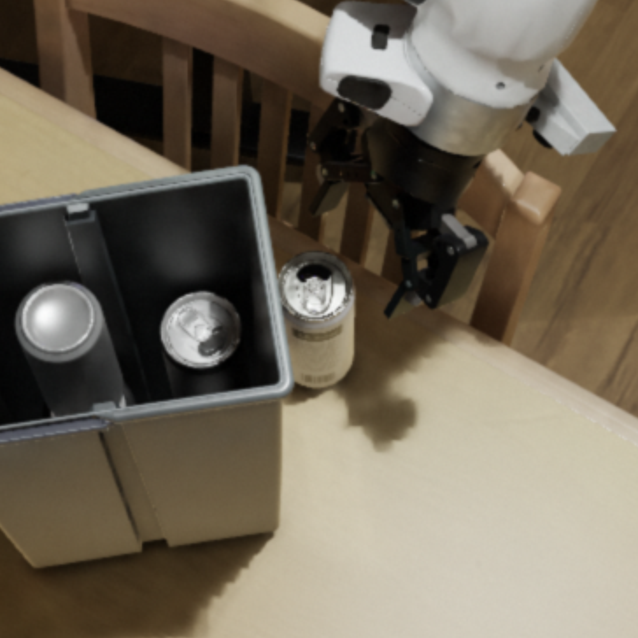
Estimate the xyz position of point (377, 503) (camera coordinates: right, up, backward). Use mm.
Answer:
(44, -140, -1460)

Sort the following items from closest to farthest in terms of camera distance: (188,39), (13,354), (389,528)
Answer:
(13,354)
(389,528)
(188,39)

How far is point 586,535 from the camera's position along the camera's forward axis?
1450 mm

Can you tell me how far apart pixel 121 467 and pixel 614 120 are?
4.398 feet

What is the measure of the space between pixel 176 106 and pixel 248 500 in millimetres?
448

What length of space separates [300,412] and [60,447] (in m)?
0.354

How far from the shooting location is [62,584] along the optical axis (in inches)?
56.65

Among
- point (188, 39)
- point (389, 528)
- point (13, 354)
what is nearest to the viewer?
point (13, 354)

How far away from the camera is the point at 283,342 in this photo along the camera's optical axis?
112.8 centimetres

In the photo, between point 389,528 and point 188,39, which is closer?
point 389,528

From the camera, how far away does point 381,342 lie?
4.944 ft

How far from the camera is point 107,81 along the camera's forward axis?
7.798 ft

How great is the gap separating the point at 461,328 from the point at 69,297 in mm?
389

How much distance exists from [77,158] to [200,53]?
620 millimetres

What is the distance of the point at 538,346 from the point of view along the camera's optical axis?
2334 mm

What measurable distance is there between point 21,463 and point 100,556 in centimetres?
27.3

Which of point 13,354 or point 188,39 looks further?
point 188,39

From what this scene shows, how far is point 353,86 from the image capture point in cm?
116.2

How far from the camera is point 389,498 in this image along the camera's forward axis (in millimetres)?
1461

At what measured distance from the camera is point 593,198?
240.4 cm

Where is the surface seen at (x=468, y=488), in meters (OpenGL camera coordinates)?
(0.113, -0.128, -1.464)

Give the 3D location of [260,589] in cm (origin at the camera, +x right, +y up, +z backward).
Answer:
(-4.4, -20.2, -143.6)
